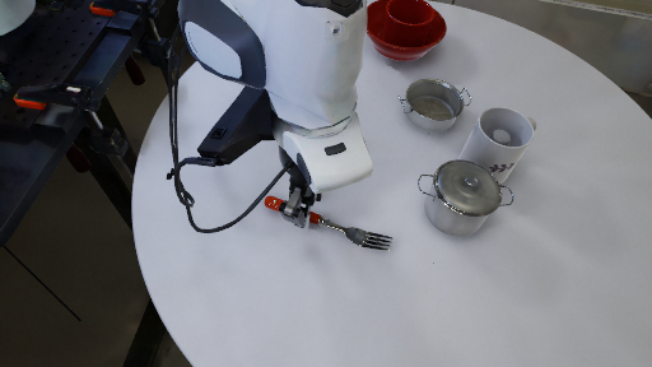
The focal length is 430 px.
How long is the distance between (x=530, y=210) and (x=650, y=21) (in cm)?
156.6

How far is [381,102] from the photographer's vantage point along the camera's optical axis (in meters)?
0.774

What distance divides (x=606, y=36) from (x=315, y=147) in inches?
74.34

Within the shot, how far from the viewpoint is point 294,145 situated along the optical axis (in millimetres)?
415

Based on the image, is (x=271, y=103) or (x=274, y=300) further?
(x=274, y=300)

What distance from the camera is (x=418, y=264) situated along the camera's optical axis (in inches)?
23.51

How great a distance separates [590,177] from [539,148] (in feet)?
0.296

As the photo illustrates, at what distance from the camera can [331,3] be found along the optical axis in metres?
0.314

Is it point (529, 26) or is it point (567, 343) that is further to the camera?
point (529, 26)

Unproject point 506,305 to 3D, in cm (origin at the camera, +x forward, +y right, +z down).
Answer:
(57.1, 24.0, 16.2)

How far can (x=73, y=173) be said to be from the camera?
60.06 inches

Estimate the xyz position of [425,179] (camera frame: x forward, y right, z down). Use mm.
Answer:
(682, 159, -7)

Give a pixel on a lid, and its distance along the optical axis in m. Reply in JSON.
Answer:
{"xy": [460, 193], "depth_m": 0.576}

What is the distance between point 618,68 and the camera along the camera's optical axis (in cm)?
187.6

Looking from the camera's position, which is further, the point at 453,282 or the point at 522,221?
the point at 522,221

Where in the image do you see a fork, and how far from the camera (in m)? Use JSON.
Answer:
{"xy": [354, 237], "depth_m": 0.612}

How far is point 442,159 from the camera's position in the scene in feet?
2.317

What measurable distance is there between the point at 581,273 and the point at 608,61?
5.459ft

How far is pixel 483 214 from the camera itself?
566 mm

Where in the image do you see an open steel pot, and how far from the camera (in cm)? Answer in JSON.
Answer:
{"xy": [445, 101], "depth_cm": 77.9}
